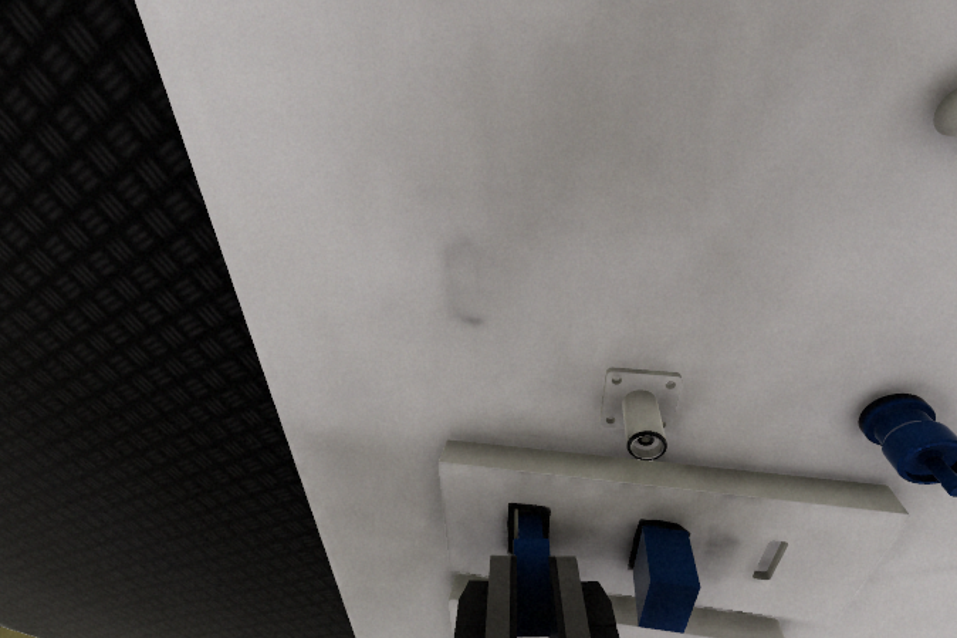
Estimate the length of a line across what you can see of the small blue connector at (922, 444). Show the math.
Real size ~ 1.3 cm
Edges: (895, 470), (944, 425)
Size in the image = sqrt((944 - 895)**2 + (470 - 425)**2) = 67 px
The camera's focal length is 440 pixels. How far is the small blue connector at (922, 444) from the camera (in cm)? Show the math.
Distance from the camera = focal length * real size / size in the image = 440 * 1.3 / 67 = 8.5 cm
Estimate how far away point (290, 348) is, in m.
0.117
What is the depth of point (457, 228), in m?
0.093
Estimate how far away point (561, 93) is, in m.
0.078
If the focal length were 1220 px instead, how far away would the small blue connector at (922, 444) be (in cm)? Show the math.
Distance from the camera = focal length * real size / size in the image = 1220 * 1.3 / 67 = 23.7 cm
